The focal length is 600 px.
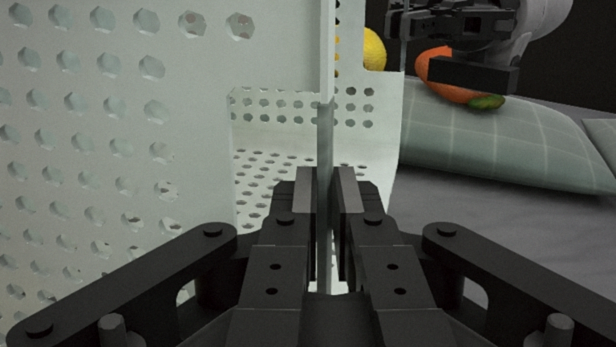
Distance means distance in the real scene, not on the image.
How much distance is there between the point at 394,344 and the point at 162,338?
0.059 metres

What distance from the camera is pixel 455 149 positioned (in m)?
1.070

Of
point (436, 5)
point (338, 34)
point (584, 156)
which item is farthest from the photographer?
point (584, 156)

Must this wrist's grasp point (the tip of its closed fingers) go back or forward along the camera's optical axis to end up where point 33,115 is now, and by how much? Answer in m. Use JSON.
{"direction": "forward", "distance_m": 0.021}

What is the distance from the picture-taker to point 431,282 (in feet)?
0.490

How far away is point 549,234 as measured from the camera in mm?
953

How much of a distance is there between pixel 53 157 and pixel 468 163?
0.919 metres

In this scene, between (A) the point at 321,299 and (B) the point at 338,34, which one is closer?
(A) the point at 321,299

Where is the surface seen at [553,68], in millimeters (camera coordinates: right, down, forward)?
(696, -297, 1691)

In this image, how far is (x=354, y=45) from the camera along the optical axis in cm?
50.6

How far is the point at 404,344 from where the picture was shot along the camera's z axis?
9.9 centimetres

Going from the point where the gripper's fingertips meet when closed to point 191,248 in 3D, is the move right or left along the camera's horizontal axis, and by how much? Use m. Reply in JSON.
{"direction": "left", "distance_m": 0.033}

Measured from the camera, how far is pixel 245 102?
1156 millimetres

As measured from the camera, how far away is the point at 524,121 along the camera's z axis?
1.156m

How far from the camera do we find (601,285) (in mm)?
830

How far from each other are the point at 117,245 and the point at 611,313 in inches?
6.82

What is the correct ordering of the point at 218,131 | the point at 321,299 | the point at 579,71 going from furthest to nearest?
the point at 579,71
the point at 218,131
the point at 321,299

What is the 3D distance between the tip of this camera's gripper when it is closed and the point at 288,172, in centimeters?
30.8

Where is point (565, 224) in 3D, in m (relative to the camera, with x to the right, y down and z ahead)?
(0.429, 0.085, 0.991)

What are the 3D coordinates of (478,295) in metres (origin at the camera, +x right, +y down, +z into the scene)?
(0.221, 0.158, 0.771)

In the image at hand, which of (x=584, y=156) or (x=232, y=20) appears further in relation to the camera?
(x=584, y=156)

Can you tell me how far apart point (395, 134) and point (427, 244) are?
39.2cm

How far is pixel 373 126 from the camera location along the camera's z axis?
1.749ft

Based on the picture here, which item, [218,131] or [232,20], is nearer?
[218,131]

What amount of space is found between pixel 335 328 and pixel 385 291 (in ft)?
0.040

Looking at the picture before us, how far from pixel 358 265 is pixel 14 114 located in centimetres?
15.0

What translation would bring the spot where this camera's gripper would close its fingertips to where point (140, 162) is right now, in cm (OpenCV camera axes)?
(-6.4, -1.3, 1.6)
